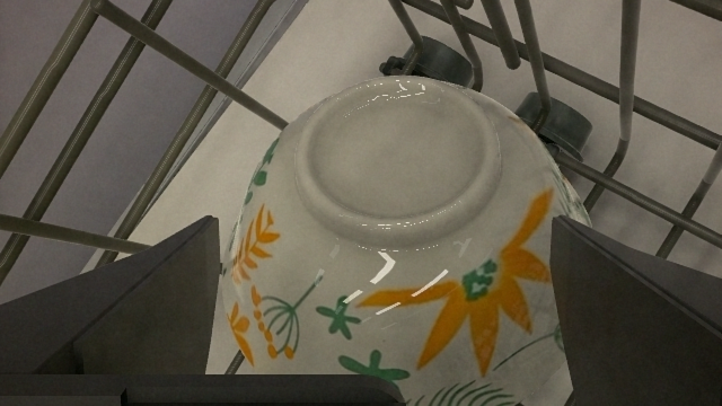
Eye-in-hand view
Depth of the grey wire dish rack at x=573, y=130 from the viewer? about 271 mm
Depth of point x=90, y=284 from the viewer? about 109 mm
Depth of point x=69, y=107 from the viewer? about 317 mm
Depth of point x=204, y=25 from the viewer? about 355 mm
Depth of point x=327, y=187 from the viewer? about 199 mm
